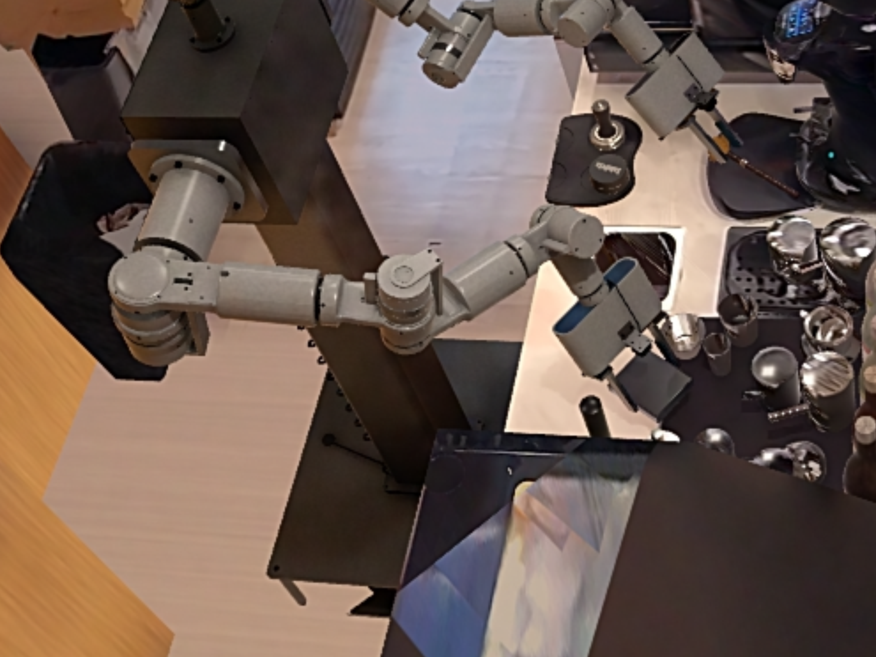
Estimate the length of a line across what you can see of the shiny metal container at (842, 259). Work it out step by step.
Real size ~ 12.2 cm
Edges: (826, 286), (866, 221)
Size in pixels = sqrt((866 - 826)**2 + (286 - 221)**2) = 76 px
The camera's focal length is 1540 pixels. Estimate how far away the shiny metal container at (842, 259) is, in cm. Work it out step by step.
Depth = focal length * real size / size in pixels = 1540 * 12.2 / 76 = 247.2 cm
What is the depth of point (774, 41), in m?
2.30
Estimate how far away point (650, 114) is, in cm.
245.0
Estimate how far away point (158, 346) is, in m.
2.00
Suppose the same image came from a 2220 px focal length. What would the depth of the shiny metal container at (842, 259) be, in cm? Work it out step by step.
Depth = focal length * real size / size in pixels = 2220 * 12.2 / 76 = 356.4 cm
